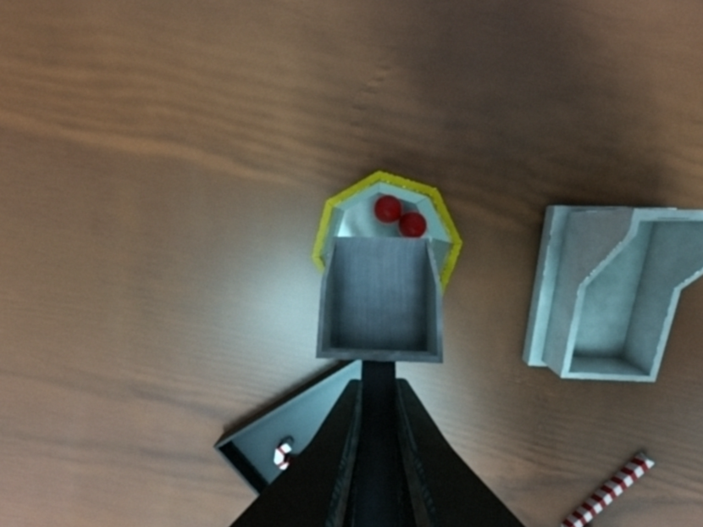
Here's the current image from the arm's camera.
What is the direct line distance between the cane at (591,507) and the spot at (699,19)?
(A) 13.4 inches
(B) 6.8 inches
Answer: (A) 13.4 inches
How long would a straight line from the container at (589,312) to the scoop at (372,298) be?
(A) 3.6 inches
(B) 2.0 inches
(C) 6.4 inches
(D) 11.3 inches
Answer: (C) 6.4 inches
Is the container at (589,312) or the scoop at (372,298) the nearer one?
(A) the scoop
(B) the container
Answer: (A) the scoop
